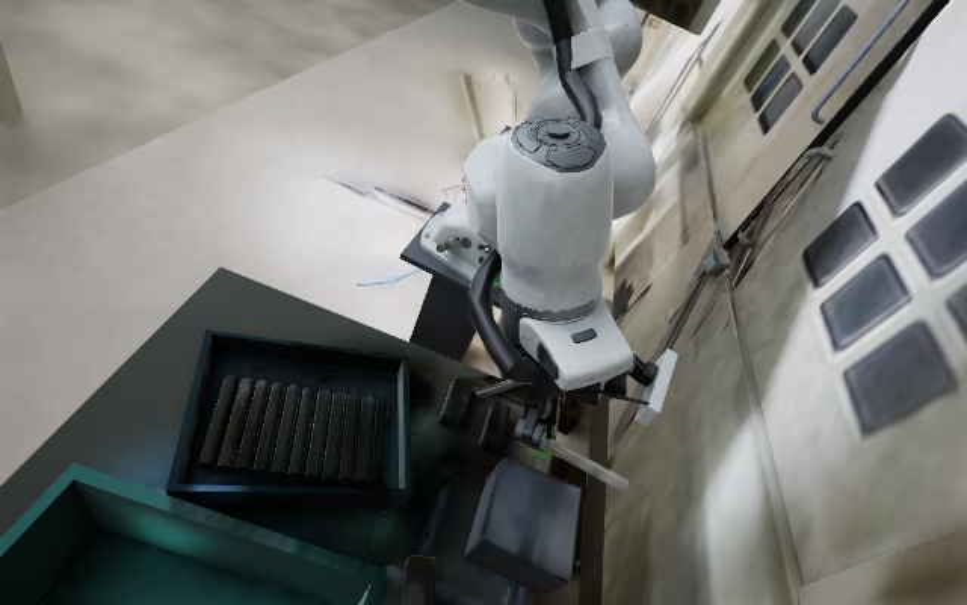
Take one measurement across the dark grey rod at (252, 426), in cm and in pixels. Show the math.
Actual size ≈ 12.3 cm
Opposite edges: (241, 473), (264, 381)
Size in pixels = √((264 - 241)² + (473 - 381)²) = 95 px
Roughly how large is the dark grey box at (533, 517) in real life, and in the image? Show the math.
Actual size ≈ 13.4 cm
Opposite edges: (509, 578), (550, 475)
Size in pixels = √((550 - 509)² + (578 - 475)²) = 111 px
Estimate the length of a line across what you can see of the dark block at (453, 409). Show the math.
Actual size ≈ 7.6 cm
Opposite edges: (447, 427), (463, 381)
Size in pixels = √((463 - 447)² + (427 - 381)²) = 49 px
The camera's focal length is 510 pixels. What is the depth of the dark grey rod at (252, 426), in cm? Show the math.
Depth = focal length × actual size / size in pixels = 510 × 12.3 / 95 = 66.0 cm
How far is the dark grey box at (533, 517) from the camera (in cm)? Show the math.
Depth = focal length × actual size / size in pixels = 510 × 13.4 / 111 = 61.6 cm
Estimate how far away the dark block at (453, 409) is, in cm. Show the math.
Depth = focal length × actual size / size in pixels = 510 × 7.6 / 49 = 79.1 cm
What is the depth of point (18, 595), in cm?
44.8
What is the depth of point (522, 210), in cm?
36.4
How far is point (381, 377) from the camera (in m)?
0.77
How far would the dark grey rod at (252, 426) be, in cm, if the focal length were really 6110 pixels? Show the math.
Depth = focal length × actual size / size in pixels = 6110 × 12.3 / 95 = 791.1 cm
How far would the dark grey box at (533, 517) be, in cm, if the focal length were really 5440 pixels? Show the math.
Depth = focal length × actual size / size in pixels = 5440 × 13.4 / 111 = 656.7 cm
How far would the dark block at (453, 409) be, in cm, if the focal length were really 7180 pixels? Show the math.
Depth = focal length × actual size / size in pixels = 7180 × 7.6 / 49 = 1113.6 cm
